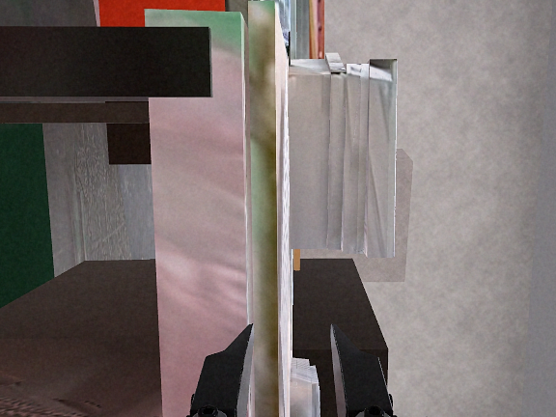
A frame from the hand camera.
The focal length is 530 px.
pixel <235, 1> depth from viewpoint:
76 centimeters
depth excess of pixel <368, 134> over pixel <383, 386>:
36 centimeters
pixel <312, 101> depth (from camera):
52 centimeters
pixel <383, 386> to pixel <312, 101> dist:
40 centimeters
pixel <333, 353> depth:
19 centimeters
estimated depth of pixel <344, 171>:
53 centimeters
